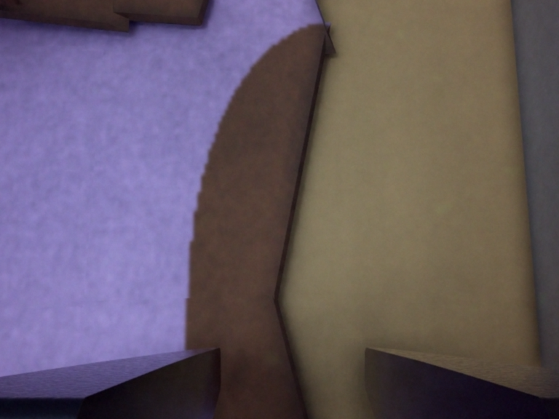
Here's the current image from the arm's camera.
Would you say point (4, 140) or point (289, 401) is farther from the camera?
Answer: Point (4, 140) is further away.
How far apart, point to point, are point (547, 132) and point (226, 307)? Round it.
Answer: Roughly 10cm in a straight line.
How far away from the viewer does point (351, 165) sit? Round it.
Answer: 15cm.
